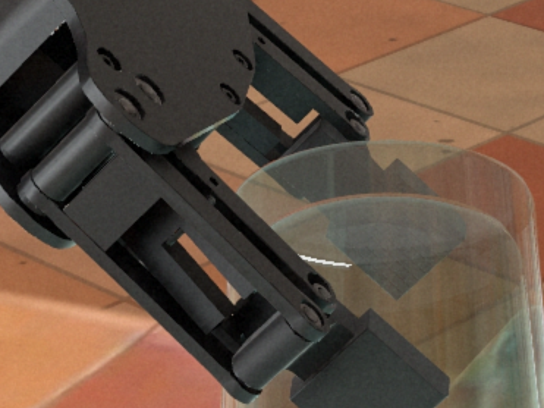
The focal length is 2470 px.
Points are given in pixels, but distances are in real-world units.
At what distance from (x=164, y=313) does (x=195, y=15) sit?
0.204 ft

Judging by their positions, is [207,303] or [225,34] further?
[225,34]

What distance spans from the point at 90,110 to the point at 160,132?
1.1 cm

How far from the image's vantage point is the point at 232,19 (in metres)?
0.429

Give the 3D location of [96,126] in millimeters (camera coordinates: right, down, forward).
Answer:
(-26, -12, 371)

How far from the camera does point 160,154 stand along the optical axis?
0.377 metres

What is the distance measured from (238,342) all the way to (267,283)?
0.062ft

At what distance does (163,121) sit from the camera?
14.84 inches

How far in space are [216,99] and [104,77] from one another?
1.21 inches

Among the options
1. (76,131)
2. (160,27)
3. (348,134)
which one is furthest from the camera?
(348,134)

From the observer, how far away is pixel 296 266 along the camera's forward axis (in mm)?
385

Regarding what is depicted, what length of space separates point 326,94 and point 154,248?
7.6 cm

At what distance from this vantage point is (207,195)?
38.1 centimetres

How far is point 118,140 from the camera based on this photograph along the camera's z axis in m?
0.371

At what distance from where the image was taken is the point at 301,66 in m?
0.453

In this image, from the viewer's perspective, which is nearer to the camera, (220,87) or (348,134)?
(220,87)

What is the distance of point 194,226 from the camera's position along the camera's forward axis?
1.225 feet

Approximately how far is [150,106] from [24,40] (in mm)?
25

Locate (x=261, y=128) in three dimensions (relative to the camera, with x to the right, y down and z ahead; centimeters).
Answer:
(-0.2, -1.4, 44.8)

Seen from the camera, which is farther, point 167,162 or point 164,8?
point 164,8

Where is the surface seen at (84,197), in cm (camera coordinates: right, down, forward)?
(-2.8, -0.1, 37.5)

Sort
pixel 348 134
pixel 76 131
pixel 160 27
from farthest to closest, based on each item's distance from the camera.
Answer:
pixel 348 134, pixel 160 27, pixel 76 131

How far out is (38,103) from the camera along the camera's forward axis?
38.2 centimetres
